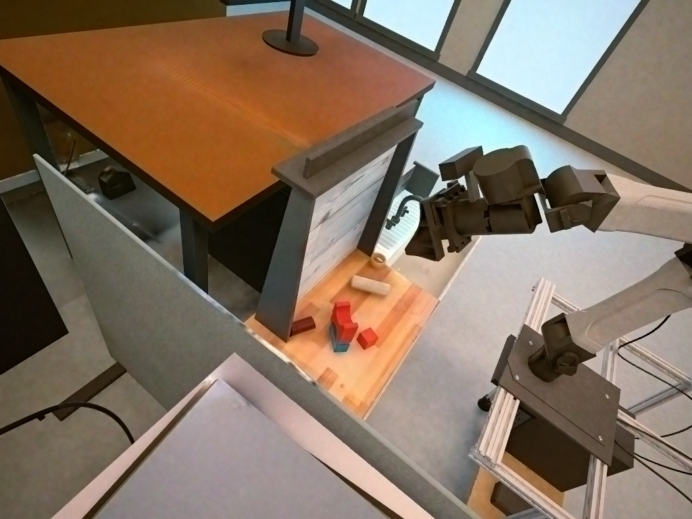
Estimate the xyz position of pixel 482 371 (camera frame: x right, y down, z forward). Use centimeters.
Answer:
(53.8, 43.9, 148.8)

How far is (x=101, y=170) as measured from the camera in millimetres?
1685

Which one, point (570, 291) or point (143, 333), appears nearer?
point (143, 333)

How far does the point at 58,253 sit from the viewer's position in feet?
4.455

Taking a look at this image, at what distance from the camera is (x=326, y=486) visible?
43.8 cm

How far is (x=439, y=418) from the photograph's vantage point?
1308 millimetres

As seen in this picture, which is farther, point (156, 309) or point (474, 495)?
point (474, 495)

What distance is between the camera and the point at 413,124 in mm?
707

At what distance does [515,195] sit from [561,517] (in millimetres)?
536

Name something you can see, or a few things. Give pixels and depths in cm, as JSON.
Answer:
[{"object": "red block", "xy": [338, 311], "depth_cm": 73.8}, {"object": "light wooden cylinder", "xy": [366, 286], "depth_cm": 86.9}]

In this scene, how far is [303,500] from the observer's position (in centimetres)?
42.2

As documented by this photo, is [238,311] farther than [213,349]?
Yes

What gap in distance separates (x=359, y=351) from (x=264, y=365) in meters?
0.268

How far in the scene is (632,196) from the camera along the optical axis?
467 mm

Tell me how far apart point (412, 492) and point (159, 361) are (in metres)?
0.651

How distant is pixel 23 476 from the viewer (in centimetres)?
92.7

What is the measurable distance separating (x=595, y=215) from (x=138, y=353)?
1.003 metres

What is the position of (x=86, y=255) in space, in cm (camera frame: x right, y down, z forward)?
(-53.3, -0.8, 77.9)
